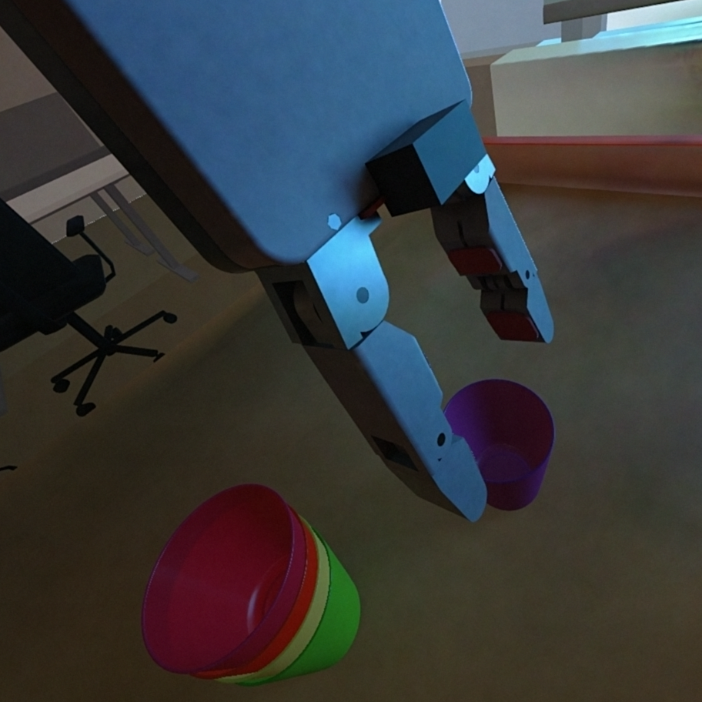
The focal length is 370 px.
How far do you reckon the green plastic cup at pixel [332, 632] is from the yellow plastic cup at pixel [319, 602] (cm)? 3.5
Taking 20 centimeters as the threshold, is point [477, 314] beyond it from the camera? Yes
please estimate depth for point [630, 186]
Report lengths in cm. 48.2
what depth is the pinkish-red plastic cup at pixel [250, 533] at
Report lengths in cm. 26.8
